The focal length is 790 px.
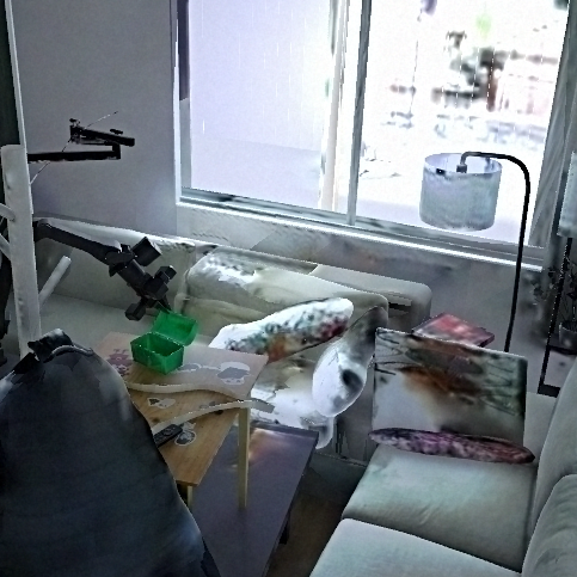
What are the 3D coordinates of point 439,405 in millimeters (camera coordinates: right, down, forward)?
(536, 417, 2821)

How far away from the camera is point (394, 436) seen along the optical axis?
109.36 inches

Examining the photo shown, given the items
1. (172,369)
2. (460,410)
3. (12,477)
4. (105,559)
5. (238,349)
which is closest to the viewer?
(12,477)

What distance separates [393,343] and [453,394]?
0.28 metres

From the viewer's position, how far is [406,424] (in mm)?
2834

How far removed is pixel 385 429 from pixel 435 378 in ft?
0.84

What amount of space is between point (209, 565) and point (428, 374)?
1.38 m

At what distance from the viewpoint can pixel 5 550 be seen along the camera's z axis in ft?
4.62

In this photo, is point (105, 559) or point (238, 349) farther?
point (238, 349)

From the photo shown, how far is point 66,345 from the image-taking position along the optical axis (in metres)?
1.36

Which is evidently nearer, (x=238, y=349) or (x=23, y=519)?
(x=23, y=519)

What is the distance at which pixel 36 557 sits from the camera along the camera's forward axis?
140.6cm

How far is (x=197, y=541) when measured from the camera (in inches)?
64.78

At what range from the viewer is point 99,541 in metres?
1.45

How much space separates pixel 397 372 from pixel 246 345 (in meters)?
0.66

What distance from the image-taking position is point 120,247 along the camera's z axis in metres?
2.15

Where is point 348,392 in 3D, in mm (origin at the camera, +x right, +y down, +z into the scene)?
(211, 367, 2799)

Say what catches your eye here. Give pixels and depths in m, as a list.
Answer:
- white pillow (330, 378): 2.892 m
- flowered pillow (315, 321): 3.186 m
- green box (173, 325): 2.285 m
- patterned cushion (439, 393): 2.822 m
- purple cushion (460, 443): 2.742 m
